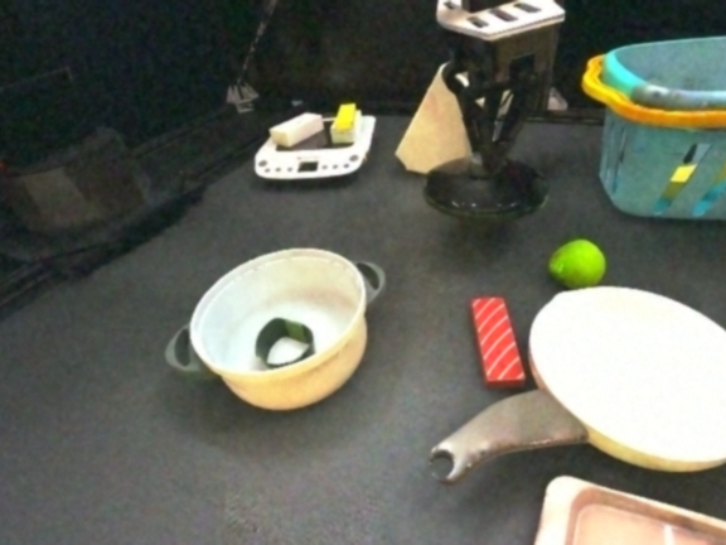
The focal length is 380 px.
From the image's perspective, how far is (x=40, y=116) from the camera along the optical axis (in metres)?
0.408

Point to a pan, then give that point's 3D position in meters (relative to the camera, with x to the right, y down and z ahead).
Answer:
(624,386), at (0.168, 0.073, 0.229)

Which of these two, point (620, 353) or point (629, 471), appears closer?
point (629, 471)

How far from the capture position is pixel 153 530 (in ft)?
0.707

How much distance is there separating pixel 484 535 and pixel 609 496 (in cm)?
6.6

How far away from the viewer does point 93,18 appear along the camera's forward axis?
57.0 cm

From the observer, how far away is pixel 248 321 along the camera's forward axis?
314 mm

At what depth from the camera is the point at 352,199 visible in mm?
466

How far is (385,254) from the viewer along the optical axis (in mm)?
374

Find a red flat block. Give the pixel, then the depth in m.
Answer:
(497, 366), 0.247 m

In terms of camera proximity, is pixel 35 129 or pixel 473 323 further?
pixel 35 129

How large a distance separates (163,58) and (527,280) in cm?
69.5

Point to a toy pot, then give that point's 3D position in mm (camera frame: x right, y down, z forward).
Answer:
[325, 294], at (-31, 19, 323)

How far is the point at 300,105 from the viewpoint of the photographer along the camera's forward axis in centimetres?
74.4

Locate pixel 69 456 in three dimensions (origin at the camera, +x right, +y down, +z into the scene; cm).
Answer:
(-18.9, 11.9, 25.8)

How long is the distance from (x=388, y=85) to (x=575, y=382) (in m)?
0.605

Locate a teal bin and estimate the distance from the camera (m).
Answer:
(654, 116), 0.266 m

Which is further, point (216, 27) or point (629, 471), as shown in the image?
point (216, 27)

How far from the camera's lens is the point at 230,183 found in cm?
54.5

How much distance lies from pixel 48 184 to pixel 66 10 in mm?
316

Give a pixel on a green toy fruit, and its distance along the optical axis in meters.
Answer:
(574, 266), 0.279 meters

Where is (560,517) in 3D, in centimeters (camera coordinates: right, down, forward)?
(9.6, 11.9, 17.6)
